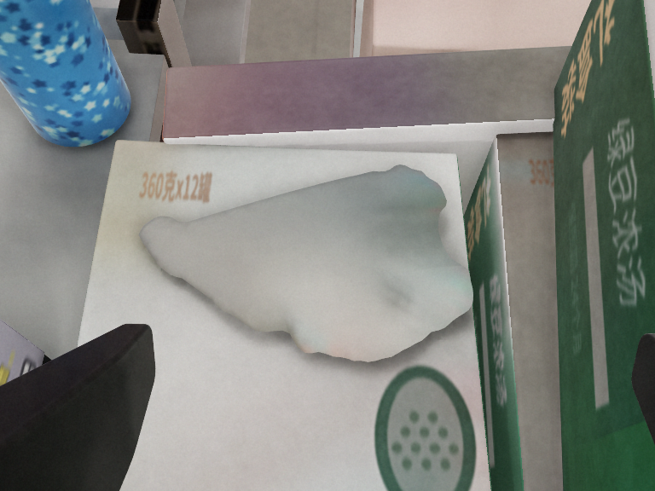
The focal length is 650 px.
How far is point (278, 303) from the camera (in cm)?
31.2
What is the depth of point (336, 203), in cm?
34.0
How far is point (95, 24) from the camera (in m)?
0.37
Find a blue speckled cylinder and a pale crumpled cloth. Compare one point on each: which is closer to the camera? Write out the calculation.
Blue speckled cylinder: pixel (71, 95), depth ≈ 37.6 cm
Pale crumpled cloth: pixel (373, 231), depth ≈ 32.2 cm
Compare the depths: 32.2 < 37.6
Closer: pale crumpled cloth
